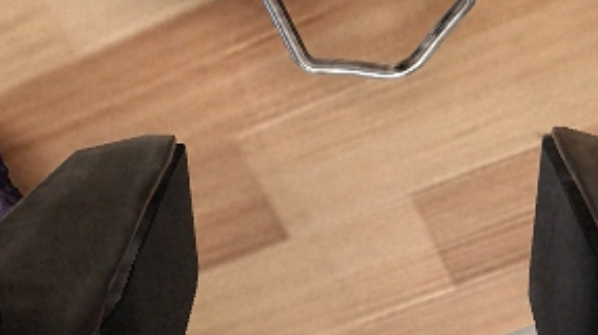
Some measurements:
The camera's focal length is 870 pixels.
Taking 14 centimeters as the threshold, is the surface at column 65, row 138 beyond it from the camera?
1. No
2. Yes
2. Yes
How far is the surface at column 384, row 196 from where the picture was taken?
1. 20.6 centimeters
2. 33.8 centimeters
1. 20.6 centimeters
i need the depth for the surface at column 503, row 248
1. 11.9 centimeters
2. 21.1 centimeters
2. 21.1 centimeters
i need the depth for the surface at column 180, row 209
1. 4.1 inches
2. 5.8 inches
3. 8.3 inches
1. 4.1 inches
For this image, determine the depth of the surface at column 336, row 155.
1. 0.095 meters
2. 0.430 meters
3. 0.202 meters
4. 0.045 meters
3. 0.202 meters
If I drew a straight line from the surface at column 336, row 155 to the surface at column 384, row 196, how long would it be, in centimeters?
1.6 centimeters
